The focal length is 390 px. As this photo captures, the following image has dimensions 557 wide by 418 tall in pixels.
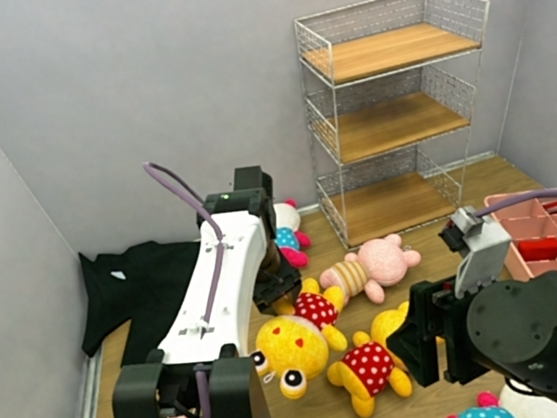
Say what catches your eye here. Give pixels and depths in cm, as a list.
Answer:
- yellow stuffed toy (311, 332): 58.5 cm
- pink stuffed toy (359, 273): 79.6 cm
- wooden shelf (371, 203): 101.3 cm

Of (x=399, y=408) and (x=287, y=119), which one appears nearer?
(x=399, y=408)

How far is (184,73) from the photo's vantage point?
77.7 centimetres

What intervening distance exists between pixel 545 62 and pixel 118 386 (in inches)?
42.56

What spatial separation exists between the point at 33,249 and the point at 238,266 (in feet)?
2.066

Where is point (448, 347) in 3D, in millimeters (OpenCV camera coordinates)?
(159, 127, 369)

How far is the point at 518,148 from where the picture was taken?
1073mm

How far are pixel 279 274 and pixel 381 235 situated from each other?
0.416 m

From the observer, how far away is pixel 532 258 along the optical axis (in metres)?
0.760

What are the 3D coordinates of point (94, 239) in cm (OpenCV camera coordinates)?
(-43.8, 6.9, 95.8)

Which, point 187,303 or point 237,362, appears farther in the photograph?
point 187,303

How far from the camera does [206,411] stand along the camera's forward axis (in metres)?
0.272

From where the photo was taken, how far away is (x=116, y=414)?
26.2cm

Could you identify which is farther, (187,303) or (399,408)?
(399,408)

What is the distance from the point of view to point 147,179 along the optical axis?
35.39 inches

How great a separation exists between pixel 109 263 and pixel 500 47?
1.102 meters

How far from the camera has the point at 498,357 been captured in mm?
257

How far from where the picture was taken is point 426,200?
0.995 meters
